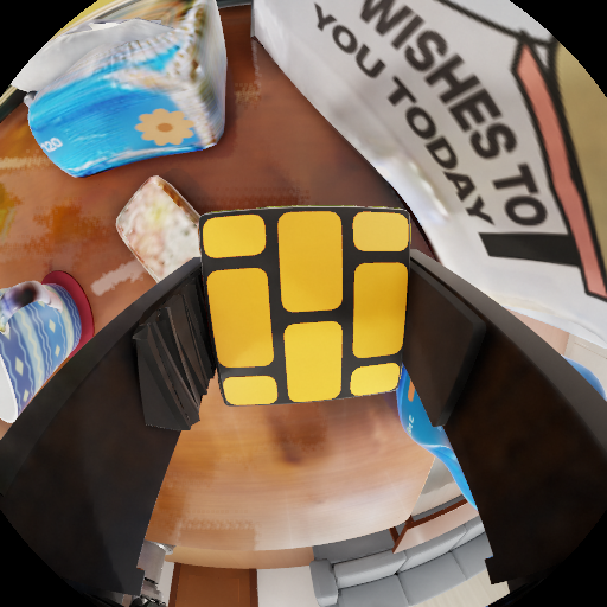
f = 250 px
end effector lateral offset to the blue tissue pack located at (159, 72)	71 mm left
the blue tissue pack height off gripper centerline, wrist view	102 mm up
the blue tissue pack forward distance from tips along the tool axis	39 mm
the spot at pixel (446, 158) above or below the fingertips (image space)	above
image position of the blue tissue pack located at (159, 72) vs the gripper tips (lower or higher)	higher
